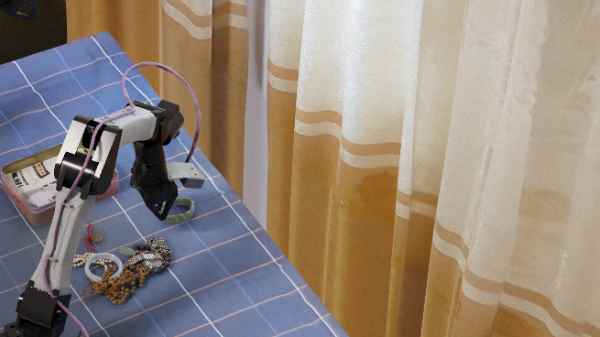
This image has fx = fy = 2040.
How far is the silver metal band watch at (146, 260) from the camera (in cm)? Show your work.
Real size: about 8.1 cm
Opposite edges: (124, 262), (164, 260)
Size in the image = sqrt((164 - 124)^2 + (262 - 260)^2) = 40 px
Distance = focal length * real size / size in the image = 2040 * 8.1 / 40 = 413.1 cm
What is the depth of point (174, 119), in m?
4.010
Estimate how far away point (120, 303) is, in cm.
397.1
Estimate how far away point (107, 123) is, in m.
3.740
